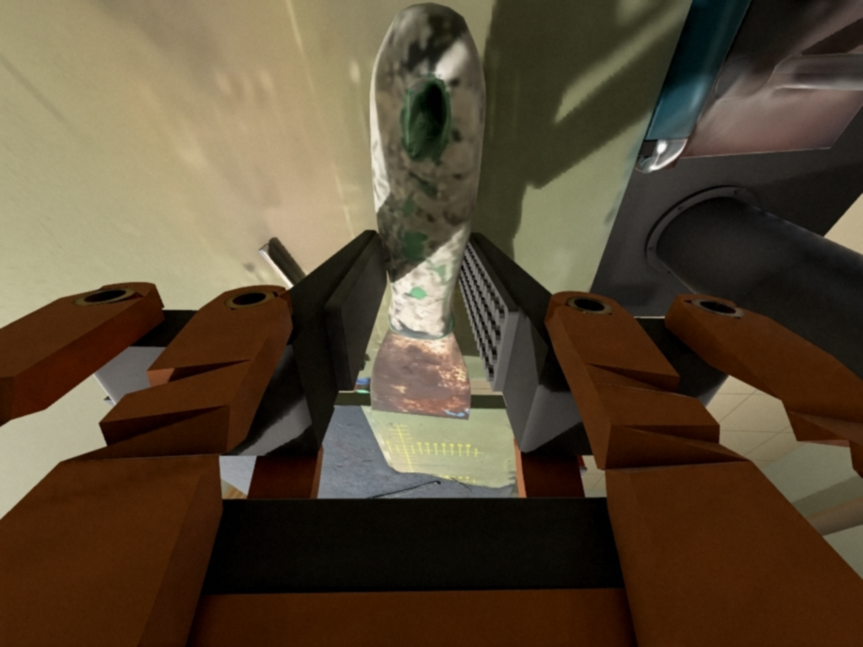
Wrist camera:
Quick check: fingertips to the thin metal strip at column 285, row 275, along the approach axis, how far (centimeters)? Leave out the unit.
6.7
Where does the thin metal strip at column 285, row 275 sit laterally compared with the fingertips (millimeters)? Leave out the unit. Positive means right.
-89
